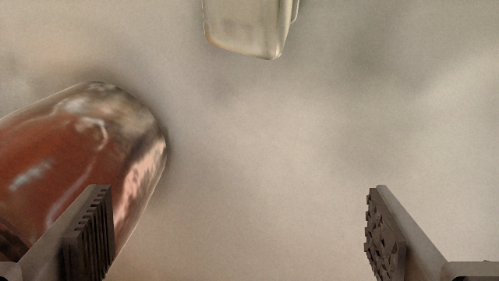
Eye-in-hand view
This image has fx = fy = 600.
Where do I need to move, side to side and up and down, to be pointing at the surface at <230, 36>? Answer in a sentence.
Answer: You point straight at the surface at <230, 36> after moving 3 mm left and 53 mm up.
From the fingertips, how far forward (along the gripper axis) is the surface at <246, 31>? Answer in a sentence.
Answer: To be level with the surface at <246, 31>, the gripper must still advance 42 mm.
quick check: the surface at <108, 160> left or right of the tool tip
Answer in a sentence.
Answer: Aligning the TCP with the surface at <108, 160> requires a shift to the left.
What's the left-right and up-down distance between where the gripper is pointing and the surface at <246, 31>? Answer in a sentence.
Answer: To line the gripper up with the surface at <246, 31>, it should move 3 mm right and 55 mm up.
Along the viewing direction, how far away is the surface at <230, 36>? Answer in a sentence.
Answer: From where the picture was taken, the surface at <230, 36> is about 218 mm away.
If the gripper moves 100 mm in the direction it points, is it still short of the surface at <108, 160>, or not? Reply YES or NO.
Answer: NO
